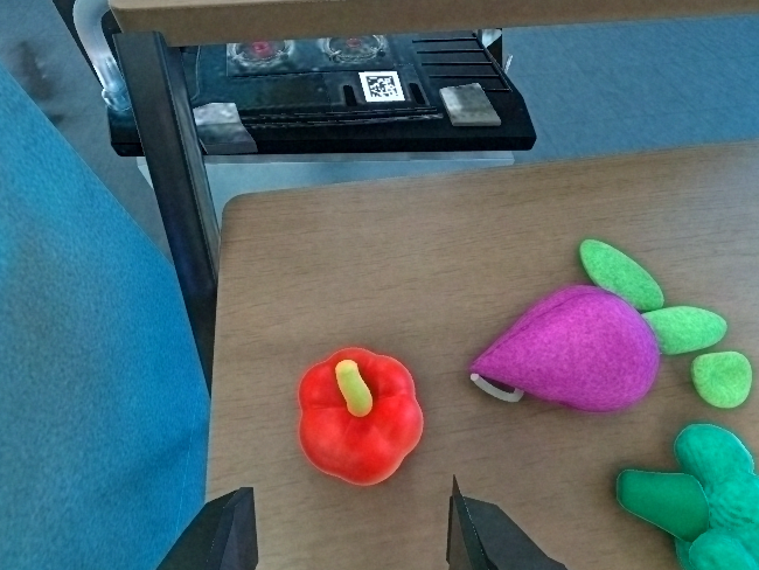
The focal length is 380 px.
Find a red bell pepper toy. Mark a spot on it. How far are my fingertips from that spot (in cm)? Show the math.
Where the fingertips would meet: at (350, 526), depth: about 10.2 cm
Red bell pepper toy: at (360, 384), depth: about 11.6 cm
Forward = object depth - fingertip depth = 11.6 - 10.2 = 1.4 cm
Right of the fingertips: about 0.3 cm
Down from the fingertips: about -3.4 cm
Straight-line distance = sqrt(forward^2 + right^2 + down^2) = sqrt(1.4^2 + 0.3^2 + (-3.4)^2) = 3.7 cm
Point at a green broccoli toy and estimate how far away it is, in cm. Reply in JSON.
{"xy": [735, 528], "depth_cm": 13.0}
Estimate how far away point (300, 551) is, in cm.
15.1
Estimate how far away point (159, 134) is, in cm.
18.7
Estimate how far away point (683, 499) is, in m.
0.138
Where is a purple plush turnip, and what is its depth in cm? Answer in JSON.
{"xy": [564, 349], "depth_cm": 15.4}
